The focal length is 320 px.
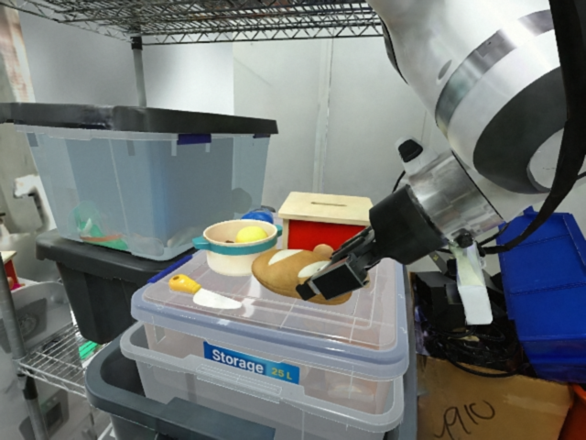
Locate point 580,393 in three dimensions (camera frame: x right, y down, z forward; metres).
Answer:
(0.431, 0.260, 0.473)

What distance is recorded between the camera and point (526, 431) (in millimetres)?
529

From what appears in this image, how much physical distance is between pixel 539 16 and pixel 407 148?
6.48 inches

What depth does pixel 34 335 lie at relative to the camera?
2.698ft

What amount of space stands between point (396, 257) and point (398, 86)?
122.6 cm

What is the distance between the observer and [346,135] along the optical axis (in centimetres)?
145.0

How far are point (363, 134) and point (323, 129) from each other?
18.6 centimetres

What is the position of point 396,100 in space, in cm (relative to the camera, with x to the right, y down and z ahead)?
(44.1, -51.1, 135.3)

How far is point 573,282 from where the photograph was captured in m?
0.50

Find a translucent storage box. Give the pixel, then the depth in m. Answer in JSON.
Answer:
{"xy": [134, 201], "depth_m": 0.610}

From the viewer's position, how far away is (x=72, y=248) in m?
0.71

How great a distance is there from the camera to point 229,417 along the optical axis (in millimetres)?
350

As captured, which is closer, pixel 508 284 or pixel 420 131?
pixel 508 284

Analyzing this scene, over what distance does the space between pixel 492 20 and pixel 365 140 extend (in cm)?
127.7

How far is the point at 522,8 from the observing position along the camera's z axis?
0.626 ft

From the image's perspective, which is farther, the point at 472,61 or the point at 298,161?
the point at 298,161

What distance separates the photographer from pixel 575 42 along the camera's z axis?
124 mm

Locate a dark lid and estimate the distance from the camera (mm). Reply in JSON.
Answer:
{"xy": [227, 122], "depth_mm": 714}

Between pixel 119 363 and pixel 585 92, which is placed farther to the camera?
pixel 119 363
